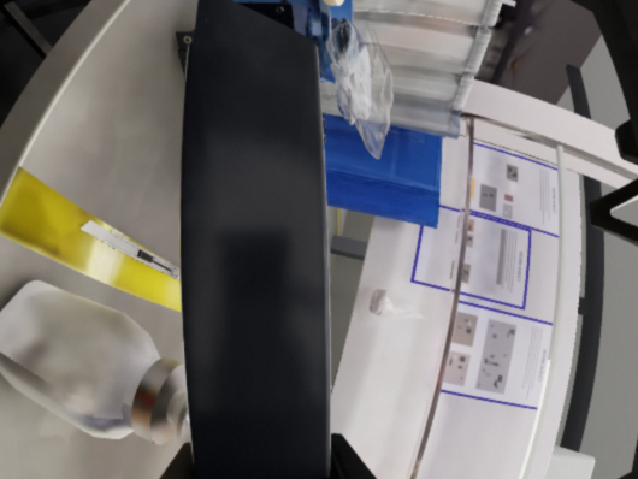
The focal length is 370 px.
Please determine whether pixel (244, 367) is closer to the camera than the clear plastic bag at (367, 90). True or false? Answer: true
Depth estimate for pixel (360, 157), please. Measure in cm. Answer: I'd estimate 82.8 cm.
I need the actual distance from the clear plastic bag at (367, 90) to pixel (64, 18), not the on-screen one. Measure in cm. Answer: The distance is about 92.5 cm.
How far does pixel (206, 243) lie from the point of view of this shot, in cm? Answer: 7.0 cm, roughly.
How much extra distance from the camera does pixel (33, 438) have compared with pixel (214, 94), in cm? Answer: Looks like 9.5 cm.
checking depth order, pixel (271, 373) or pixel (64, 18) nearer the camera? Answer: It's pixel (271, 373).
